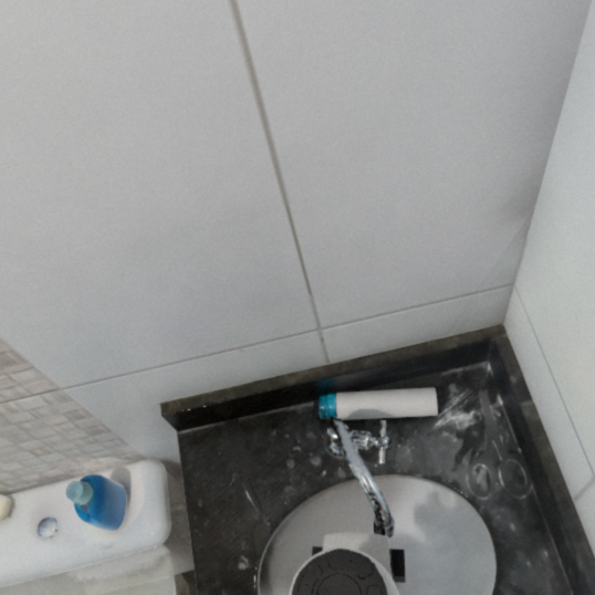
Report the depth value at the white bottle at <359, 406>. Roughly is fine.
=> about 0.98 metres
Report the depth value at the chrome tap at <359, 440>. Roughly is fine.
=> about 0.94 metres
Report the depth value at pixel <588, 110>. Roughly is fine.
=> about 0.55 metres
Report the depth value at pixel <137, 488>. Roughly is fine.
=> about 1.14 metres
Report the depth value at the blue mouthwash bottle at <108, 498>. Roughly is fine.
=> about 1.06 metres
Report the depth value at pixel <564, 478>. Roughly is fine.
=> about 0.85 metres
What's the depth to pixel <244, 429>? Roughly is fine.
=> about 1.03 metres
